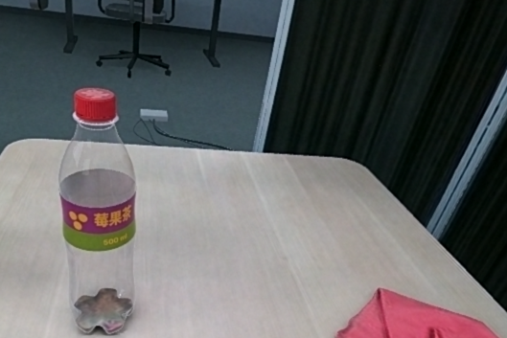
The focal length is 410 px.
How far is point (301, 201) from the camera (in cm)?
69.1
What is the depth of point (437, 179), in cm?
97.2
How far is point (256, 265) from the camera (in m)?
0.529
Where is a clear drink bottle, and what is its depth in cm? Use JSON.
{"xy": [93, 229], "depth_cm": 32.7}
